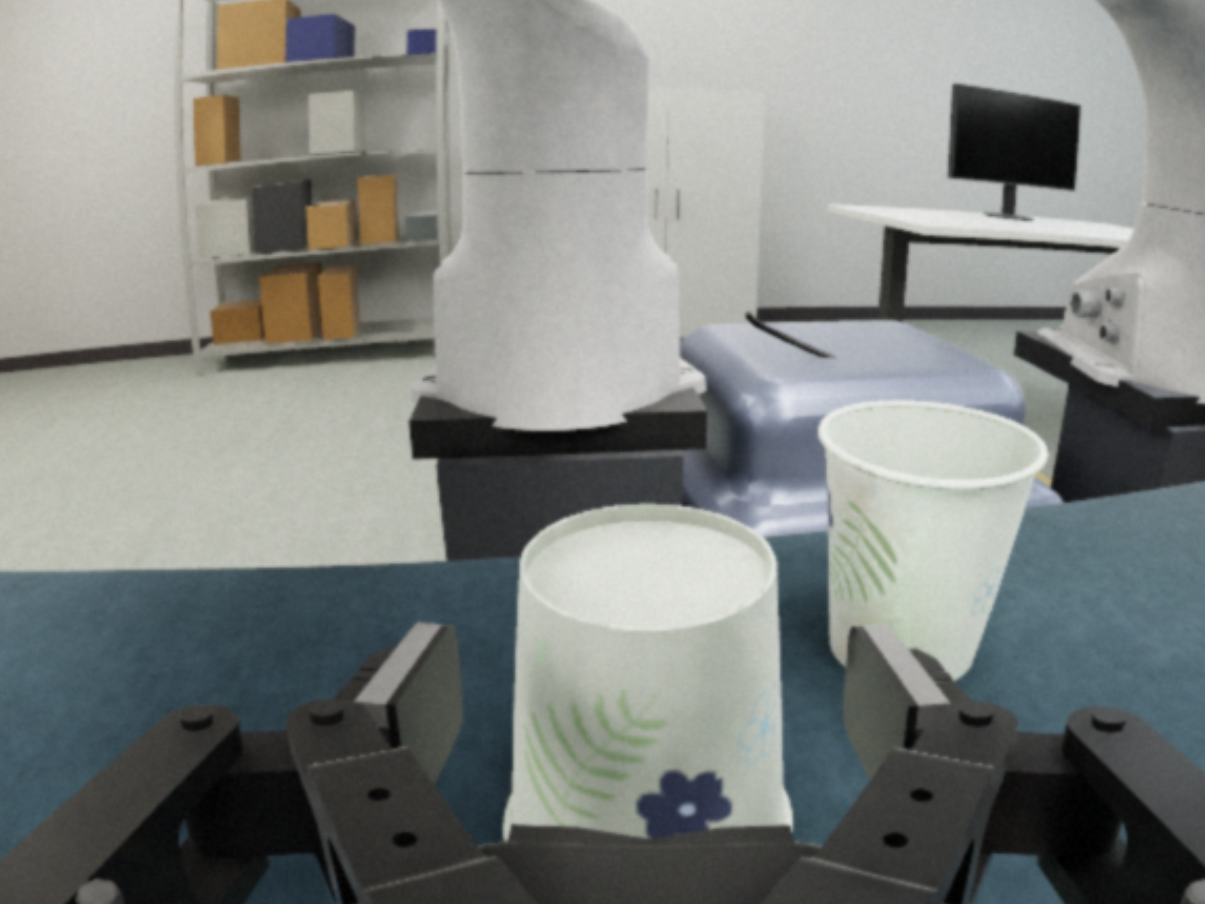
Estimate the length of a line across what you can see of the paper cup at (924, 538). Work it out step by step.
Actual size: about 6.0 cm
Opposite edges: (828, 526), (1011, 550)
Size in pixels = sqrt((1011 - 828)^2 + (550 - 526)^2) = 185 px
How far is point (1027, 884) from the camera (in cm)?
17.4
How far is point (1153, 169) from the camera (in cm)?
53.4
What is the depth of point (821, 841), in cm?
19.3
